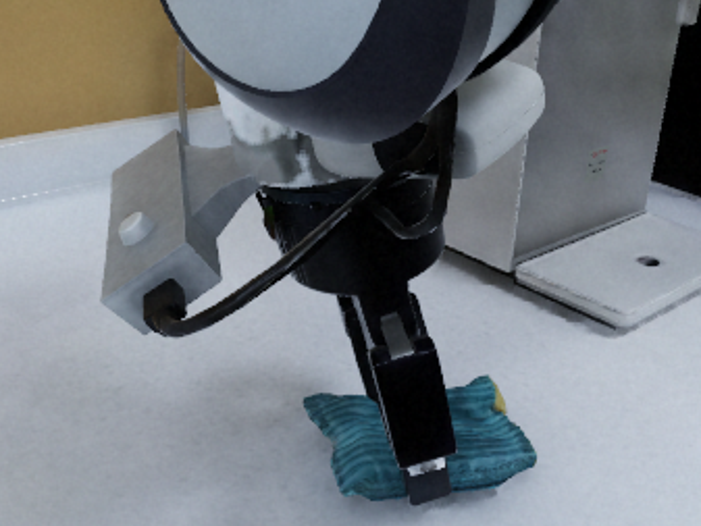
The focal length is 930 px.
The actual distance between the drip tray at pixel (595, 273) and point (102, 448) is close to 364 mm.
The actual distance between point (78, 265) and point (589, 90) is close to 397 mm.
The actual distance between point (223, 156) and point (132, 169) is close to 54 mm.
The actual distance between point (73, 104) and point (568, 296) is close to 463 mm.
